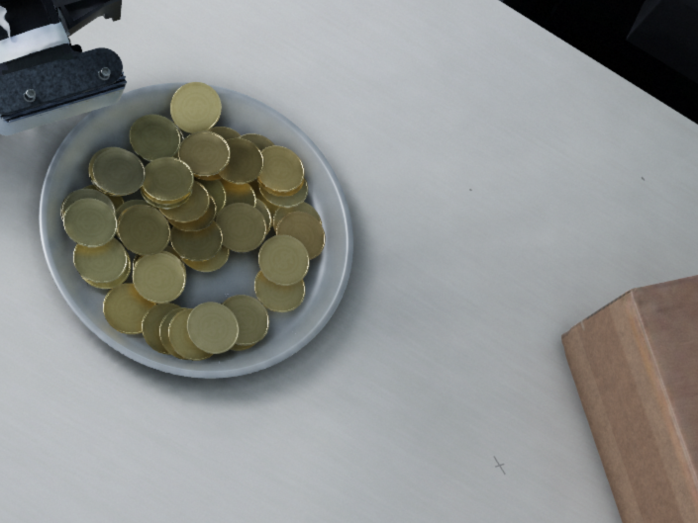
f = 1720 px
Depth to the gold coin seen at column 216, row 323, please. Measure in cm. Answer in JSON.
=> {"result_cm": 107.1}
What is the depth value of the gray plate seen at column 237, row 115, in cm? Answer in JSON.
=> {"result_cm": 113.1}
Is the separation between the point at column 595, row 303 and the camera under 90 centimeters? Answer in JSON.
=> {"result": false}
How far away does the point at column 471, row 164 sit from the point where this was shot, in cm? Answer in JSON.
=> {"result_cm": 118.0}
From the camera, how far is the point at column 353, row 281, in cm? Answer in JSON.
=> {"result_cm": 112.1}
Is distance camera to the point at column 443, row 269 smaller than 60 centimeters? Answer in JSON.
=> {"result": false}
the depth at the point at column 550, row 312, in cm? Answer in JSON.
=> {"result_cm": 115.5}
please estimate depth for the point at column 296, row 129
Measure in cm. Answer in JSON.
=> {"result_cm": 112.9}
